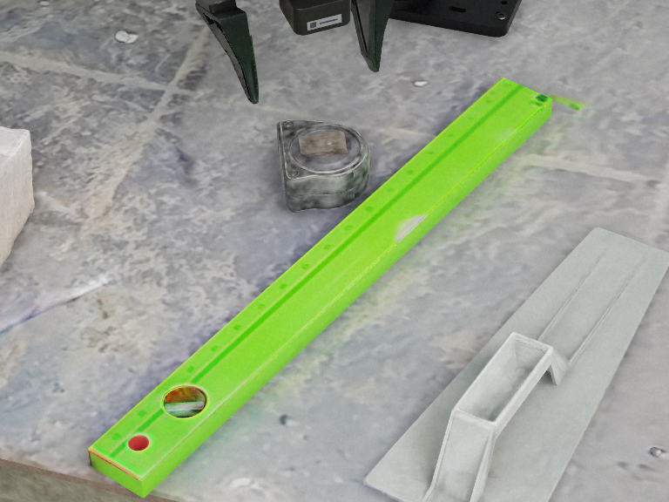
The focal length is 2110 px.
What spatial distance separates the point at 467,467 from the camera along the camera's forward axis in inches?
53.67

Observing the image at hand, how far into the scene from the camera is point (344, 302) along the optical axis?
1.499 metres

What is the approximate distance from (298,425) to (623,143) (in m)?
0.382

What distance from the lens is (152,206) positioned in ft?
5.218

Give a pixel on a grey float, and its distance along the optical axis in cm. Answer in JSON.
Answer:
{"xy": [469, 425], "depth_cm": 135.6}

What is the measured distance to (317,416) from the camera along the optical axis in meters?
1.431

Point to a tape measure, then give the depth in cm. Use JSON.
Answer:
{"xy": [308, 163], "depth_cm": 156.7}

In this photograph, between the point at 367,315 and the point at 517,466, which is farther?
the point at 367,315

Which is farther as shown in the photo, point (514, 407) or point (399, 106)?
point (399, 106)

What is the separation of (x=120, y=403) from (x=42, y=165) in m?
0.264

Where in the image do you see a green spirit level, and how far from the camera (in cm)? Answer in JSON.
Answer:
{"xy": [158, 436], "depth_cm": 139.6}

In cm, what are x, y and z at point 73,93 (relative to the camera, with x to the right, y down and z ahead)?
(-20.9, -12.6, 169.2)

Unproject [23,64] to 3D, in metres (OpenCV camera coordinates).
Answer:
(-0.254, -0.151, 1.720)

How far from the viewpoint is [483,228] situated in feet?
5.139

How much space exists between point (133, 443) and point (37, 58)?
44.8cm

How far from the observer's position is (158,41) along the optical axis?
1.741 metres

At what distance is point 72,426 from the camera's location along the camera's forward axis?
1.428 metres

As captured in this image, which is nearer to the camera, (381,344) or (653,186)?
(381,344)

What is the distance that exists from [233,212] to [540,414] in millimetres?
302

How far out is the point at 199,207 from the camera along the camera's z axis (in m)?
1.589
